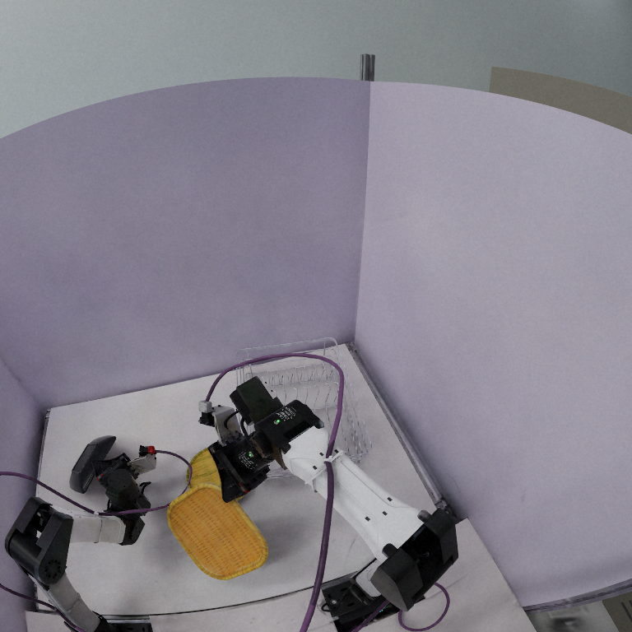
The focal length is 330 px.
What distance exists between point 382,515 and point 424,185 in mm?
584

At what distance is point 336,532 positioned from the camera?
657mm

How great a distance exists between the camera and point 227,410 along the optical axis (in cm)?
53.9

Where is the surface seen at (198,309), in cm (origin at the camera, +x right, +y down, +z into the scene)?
(-33.3, -1.8, 88.6)

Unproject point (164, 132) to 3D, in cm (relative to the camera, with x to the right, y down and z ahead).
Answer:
(-32.3, -39.2, 57.0)

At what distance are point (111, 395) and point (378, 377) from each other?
0.93 meters

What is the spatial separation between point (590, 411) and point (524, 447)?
171 millimetres

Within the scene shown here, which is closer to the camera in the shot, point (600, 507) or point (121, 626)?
point (600, 507)

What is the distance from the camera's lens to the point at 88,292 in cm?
72.3

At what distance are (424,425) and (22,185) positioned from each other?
3.880ft

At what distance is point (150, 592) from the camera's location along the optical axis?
494mm

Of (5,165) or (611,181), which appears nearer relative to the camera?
(611,181)

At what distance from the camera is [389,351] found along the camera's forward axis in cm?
93.8

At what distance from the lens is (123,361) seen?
2.955ft

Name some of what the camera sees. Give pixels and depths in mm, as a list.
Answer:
- black square plate [102, 446]: 680 mm

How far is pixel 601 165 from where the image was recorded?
253mm

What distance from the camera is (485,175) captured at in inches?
17.50

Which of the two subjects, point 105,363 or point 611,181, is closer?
point 611,181
